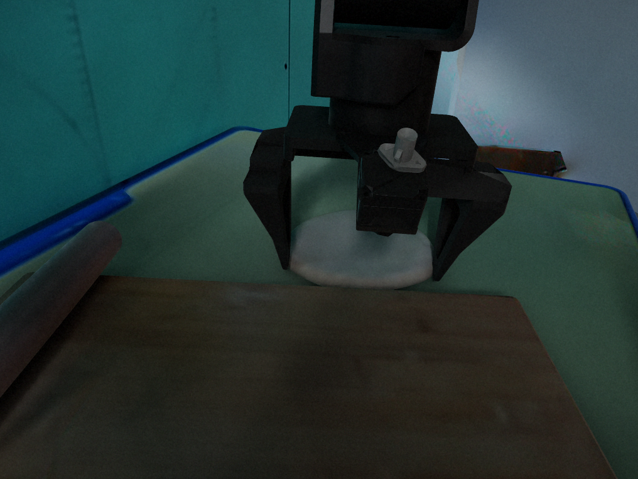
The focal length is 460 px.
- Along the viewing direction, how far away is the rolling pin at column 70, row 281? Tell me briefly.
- Approximately 23.9 centimeters.
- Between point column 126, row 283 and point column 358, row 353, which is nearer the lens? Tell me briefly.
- That would be point column 358, row 353.
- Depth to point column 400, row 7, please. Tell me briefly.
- It's 21.4 centimeters away.
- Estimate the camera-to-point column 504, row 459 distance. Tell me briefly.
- It's roughly 18.2 centimeters from the lens.
